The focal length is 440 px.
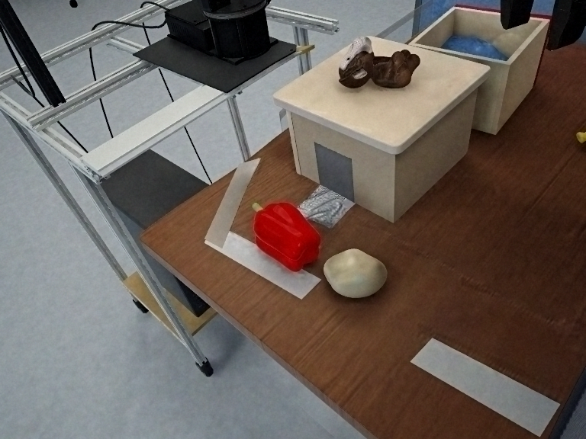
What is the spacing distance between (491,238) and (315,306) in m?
0.173

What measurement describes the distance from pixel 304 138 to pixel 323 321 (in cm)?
19.0

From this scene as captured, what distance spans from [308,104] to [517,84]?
0.251 metres

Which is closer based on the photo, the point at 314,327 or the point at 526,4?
the point at 314,327

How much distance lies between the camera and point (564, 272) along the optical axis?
1.204 ft

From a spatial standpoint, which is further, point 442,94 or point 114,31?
point 114,31

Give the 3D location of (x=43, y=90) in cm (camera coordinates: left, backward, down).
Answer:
(36.4, -64.5, -18.9)

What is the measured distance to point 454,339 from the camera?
13.40 inches

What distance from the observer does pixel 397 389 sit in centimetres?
32.1

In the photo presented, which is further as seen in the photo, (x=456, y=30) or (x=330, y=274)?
(x=456, y=30)

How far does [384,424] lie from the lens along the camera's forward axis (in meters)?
0.305

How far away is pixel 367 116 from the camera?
38.8 cm

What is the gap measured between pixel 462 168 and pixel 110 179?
77.1 cm

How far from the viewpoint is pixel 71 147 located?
24.27 inches

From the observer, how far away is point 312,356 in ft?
1.142

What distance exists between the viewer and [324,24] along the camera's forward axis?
0.785m

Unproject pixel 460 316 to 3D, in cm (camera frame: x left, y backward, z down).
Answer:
(-13.4, -35.3, 7.8)
